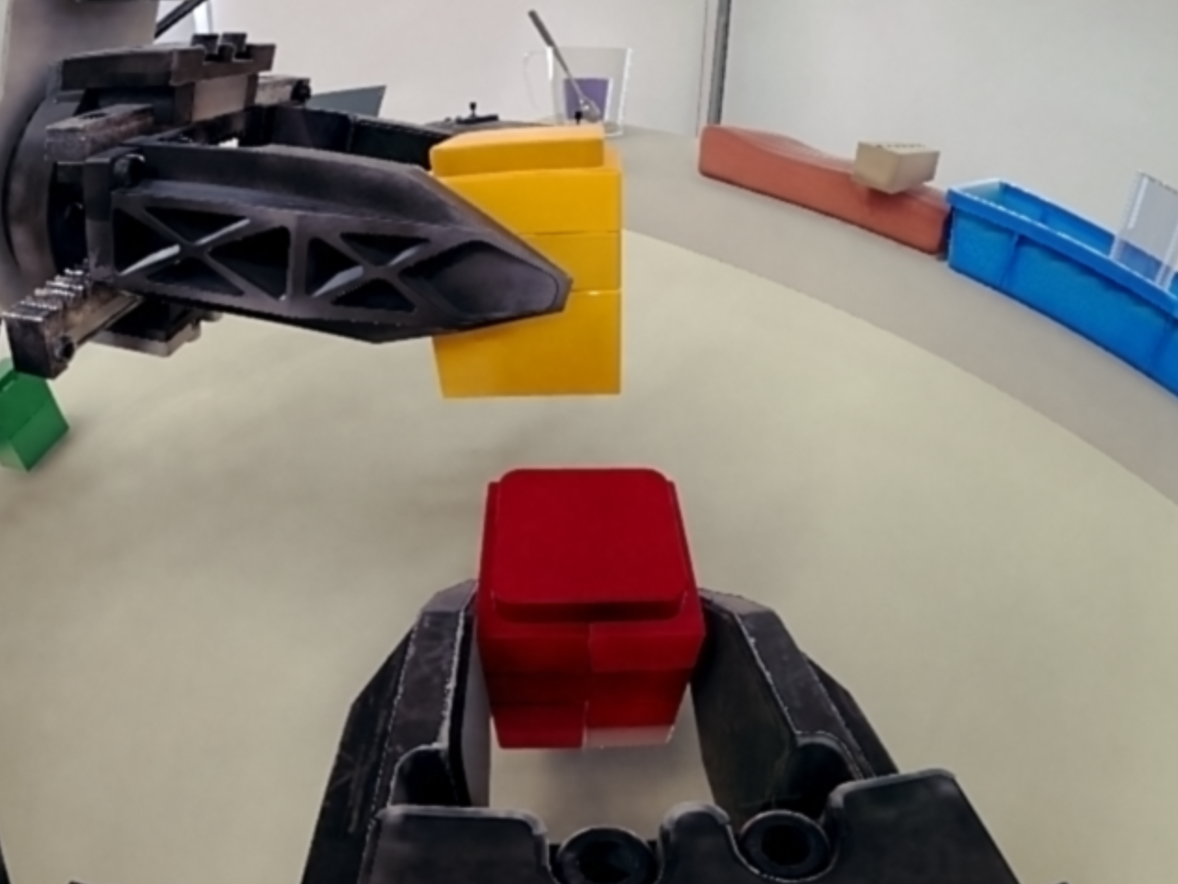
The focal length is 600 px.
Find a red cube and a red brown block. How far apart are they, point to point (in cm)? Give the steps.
Red cube: at (600, 644), depth ≈ 8.1 cm
Red brown block: at (830, 187), depth ≈ 40.0 cm
Offset in the image plane ≈ 34.5 cm
Depth offset = 40.0 - 8.1 = 31.9 cm
Total distance = √(offset in the image plane² + depth offset²) = √(34.5² + 31.9²) = 47.0 cm
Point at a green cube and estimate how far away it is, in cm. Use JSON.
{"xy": [32, 414], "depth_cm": 18.2}
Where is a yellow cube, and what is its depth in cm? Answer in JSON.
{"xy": [557, 352], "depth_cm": 9.6}
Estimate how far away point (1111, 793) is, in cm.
10.6
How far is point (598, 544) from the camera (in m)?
0.09
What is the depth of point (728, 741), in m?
0.08
